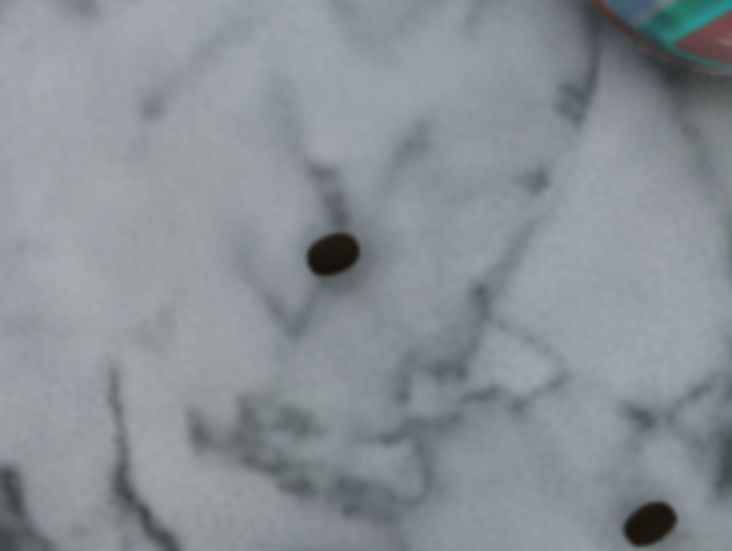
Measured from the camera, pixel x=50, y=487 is 18.6cm away.
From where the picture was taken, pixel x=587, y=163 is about 18.7cm away.
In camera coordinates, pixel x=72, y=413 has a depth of 18.6cm.
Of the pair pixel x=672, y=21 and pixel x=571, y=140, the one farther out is pixel x=571, y=140.
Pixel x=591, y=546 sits 19.1cm from the camera.
